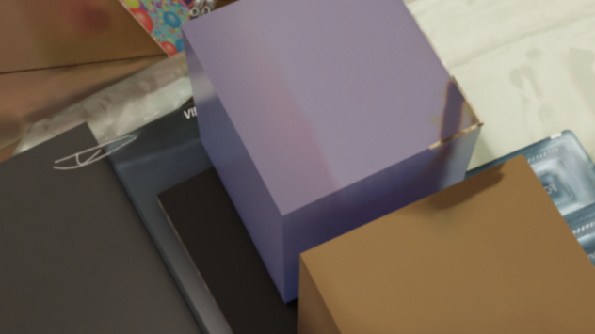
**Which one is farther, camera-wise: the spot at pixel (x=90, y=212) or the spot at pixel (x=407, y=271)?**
That's the spot at pixel (x=90, y=212).

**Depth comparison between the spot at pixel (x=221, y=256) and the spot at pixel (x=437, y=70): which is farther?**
My answer is the spot at pixel (x=221, y=256).

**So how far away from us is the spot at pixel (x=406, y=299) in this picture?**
Roughly 98.2 centimetres.

